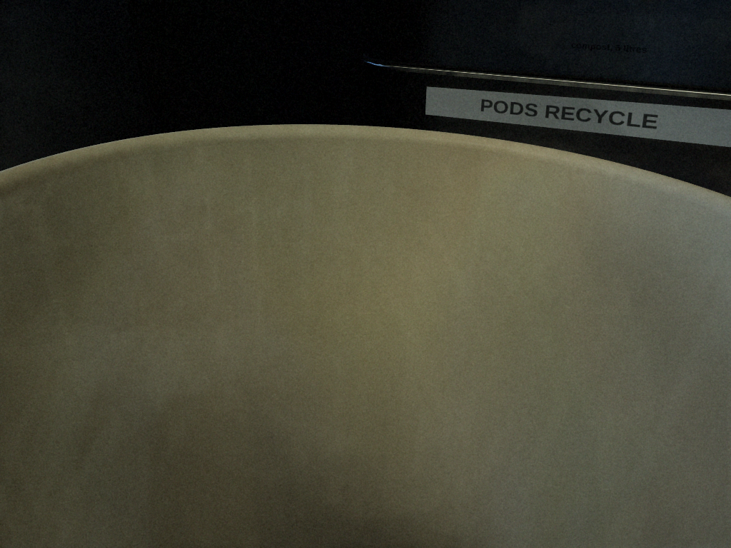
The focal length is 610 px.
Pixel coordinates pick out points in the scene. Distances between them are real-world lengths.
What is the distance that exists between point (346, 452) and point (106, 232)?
0.060m

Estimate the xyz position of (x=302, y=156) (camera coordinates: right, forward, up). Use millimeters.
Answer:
(-9, 91, 17)

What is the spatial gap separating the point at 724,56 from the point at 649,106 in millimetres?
27

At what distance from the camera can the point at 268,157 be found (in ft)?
0.290

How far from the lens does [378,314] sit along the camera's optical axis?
102mm

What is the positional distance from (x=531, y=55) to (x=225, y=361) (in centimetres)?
19.4

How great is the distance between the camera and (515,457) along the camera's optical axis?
10.2 cm

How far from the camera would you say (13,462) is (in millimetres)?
61

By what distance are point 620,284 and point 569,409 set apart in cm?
2.2

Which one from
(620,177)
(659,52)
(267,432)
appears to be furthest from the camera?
(659,52)

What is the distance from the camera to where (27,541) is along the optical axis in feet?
0.204

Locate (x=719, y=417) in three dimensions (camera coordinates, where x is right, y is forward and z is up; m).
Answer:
(0.041, 0.071, -0.017)

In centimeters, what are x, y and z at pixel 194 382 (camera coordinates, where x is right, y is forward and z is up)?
(-2.6, 9.1, -1.6)

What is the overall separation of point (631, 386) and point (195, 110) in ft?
0.666

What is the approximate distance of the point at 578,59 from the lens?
0.750 feet

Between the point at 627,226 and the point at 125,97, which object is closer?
the point at 627,226

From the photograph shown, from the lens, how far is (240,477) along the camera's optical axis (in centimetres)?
10.3

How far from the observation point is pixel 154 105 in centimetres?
22.4

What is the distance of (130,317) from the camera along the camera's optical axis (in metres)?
0.079

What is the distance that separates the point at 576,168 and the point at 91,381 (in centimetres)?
7.0

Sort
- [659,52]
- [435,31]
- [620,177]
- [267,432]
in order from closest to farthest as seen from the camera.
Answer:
[620,177], [267,432], [659,52], [435,31]

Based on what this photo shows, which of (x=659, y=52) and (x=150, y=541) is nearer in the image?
(x=150, y=541)

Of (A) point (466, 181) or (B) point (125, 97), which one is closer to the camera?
(A) point (466, 181)
